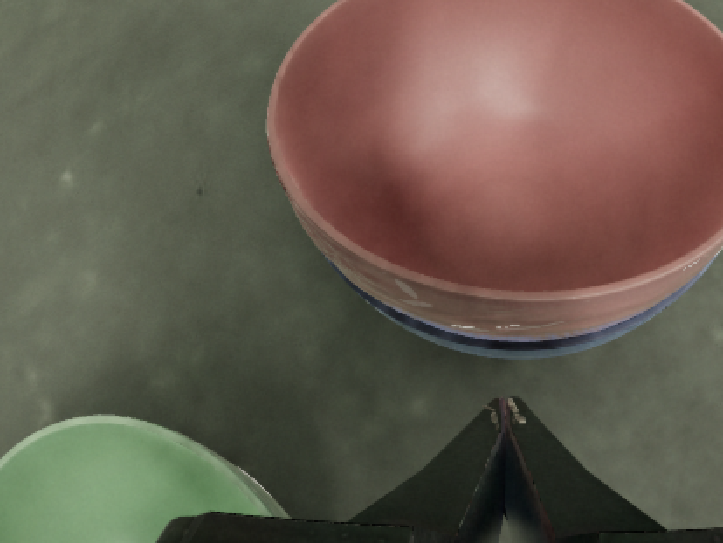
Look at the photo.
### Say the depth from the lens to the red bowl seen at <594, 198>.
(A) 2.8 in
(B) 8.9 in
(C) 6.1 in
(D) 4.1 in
B

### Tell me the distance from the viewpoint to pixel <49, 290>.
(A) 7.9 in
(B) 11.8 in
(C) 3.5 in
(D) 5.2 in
B

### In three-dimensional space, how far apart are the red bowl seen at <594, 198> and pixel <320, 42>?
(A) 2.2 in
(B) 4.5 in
B

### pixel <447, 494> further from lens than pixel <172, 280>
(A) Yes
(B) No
B

